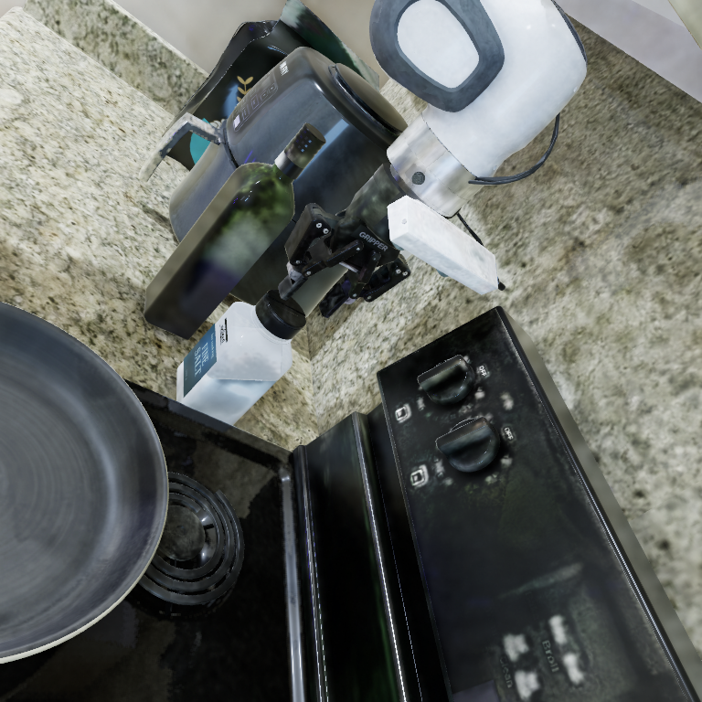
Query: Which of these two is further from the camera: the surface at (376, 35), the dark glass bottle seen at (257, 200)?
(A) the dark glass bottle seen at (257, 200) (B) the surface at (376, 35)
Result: (A) the dark glass bottle seen at (257, 200)
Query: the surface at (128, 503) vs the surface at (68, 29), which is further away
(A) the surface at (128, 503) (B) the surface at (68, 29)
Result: (B) the surface at (68, 29)
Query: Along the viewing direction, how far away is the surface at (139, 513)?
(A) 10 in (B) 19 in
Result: (B) 19 in
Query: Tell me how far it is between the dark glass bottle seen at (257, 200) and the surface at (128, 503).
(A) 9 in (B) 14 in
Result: (B) 14 in
